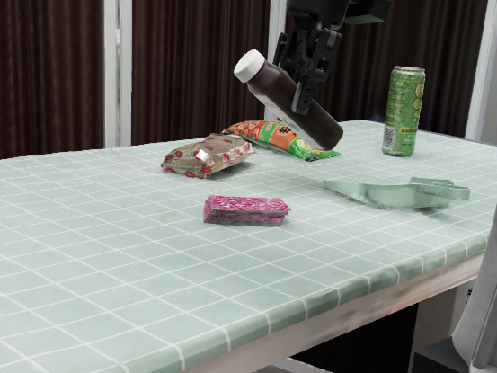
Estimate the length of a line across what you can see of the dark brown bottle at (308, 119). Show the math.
True size ≈ 14.2 cm
Edges: (257, 72), (336, 145)
Size in pixels = sqrt((336 - 257)^2 + (145 - 72)^2) = 108 px
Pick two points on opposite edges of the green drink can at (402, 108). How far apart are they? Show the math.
True size ≈ 14.9 cm
Edges: (396, 157), (409, 67)
Size in pixels = sqrt((409 - 396)^2 + (157 - 67)^2) = 91 px
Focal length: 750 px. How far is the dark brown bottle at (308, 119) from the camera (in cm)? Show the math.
Depth = focal length * true size / size in pixels = 750 * 14.2 / 108 = 98.6 cm
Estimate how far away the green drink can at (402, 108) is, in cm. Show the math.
Depth = focal length * true size / size in pixels = 750 * 14.9 / 91 = 122.8 cm
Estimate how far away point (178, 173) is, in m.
1.043
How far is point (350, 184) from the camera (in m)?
0.985
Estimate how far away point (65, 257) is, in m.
0.703
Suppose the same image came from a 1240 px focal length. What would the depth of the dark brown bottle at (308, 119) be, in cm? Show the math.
Depth = focal length * true size / size in pixels = 1240 * 14.2 / 108 = 163.0 cm
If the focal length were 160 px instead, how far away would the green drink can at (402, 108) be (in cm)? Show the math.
Depth = focal length * true size / size in pixels = 160 * 14.9 / 91 = 26.2 cm
